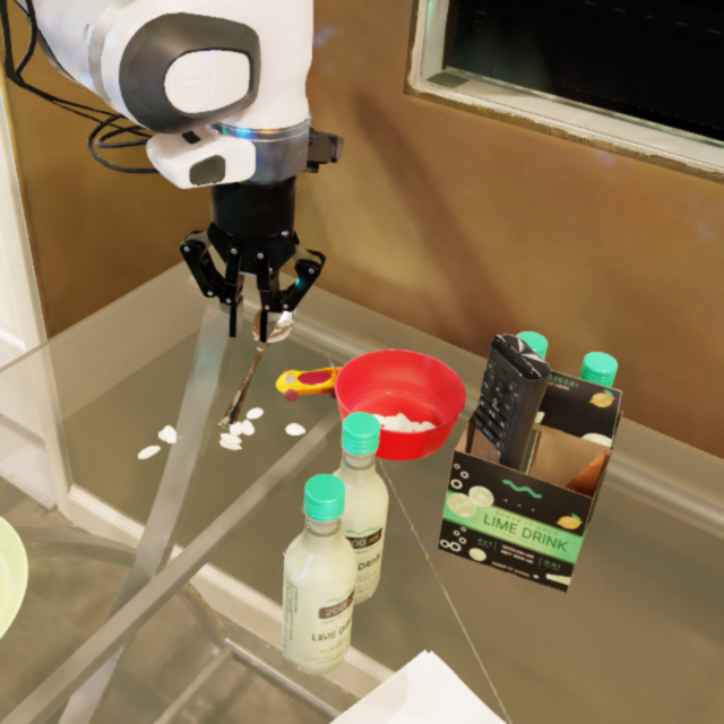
The z-distance from the camera to the red bowl at (x=364, y=377) is 86.9 cm.
The distance from the camera to the surface at (x=266, y=283) exceeds that to the cardboard bottle carrier at (x=523, y=527) by 14.0 cm.
The surface at (x=267, y=306) sits 84.5 cm from the camera.
Between the metal spoon at (x=277, y=333) and the black remote at (x=501, y=430), the one that comes first in depth is the black remote.
